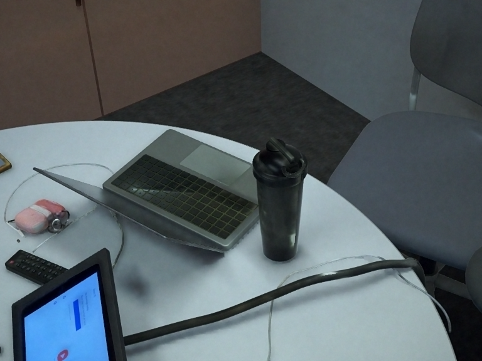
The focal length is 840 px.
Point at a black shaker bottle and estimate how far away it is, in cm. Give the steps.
Location: (280, 169)
Endpoints: (258, 199), (302, 199)
Size in the image = 302 - 258 = 44 px
True size ≈ 7.6 cm
Distance from the camera = focal length · true size / size in the image = 840 · 7.6 / 44 = 145.1 cm
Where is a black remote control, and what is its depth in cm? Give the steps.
Location: (25, 266)
Endpoints: (30, 280), (40, 257)
Size in the image = √((40 - 30)² + (280 - 257)²) = 25 px
True size ≈ 4.7 cm
Distance from the camera = focal length · true size / size in the image = 840 · 4.7 / 25 = 157.9 cm
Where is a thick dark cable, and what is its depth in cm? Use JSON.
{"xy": [186, 323], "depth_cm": 137.8}
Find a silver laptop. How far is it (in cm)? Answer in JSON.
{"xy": [201, 214], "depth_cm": 159.1}
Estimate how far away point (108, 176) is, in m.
1.709
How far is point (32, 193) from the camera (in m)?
1.677
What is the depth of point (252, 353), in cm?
136.8
